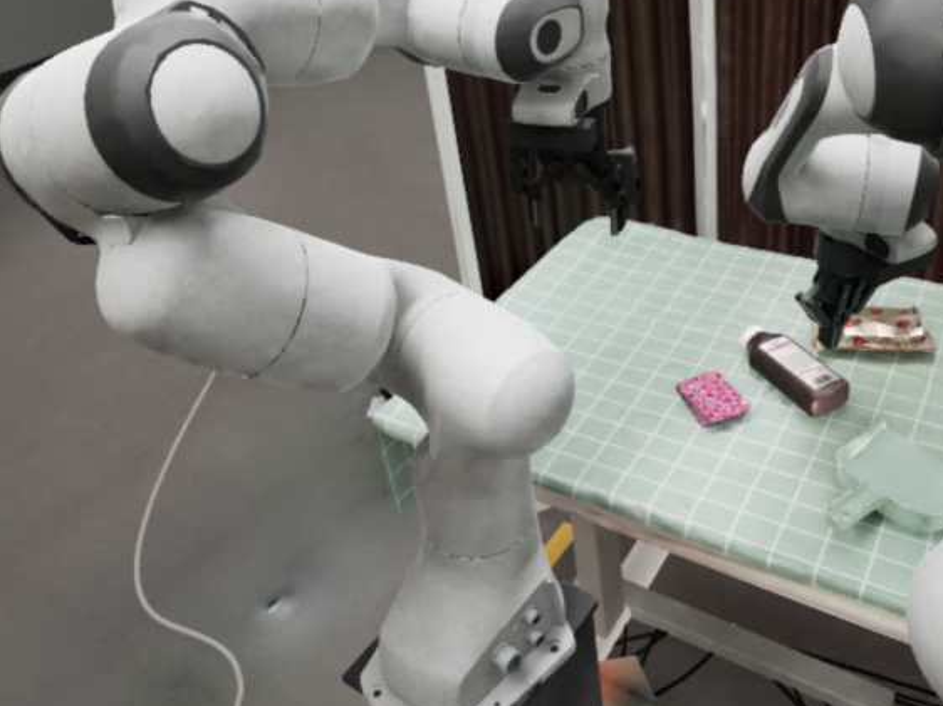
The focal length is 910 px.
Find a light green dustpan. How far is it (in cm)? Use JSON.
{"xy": [903, 497], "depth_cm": 101.7}
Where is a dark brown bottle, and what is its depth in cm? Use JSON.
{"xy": [781, 356], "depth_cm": 119.7}
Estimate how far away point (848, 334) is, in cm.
124.1
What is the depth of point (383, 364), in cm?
75.3
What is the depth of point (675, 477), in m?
1.09
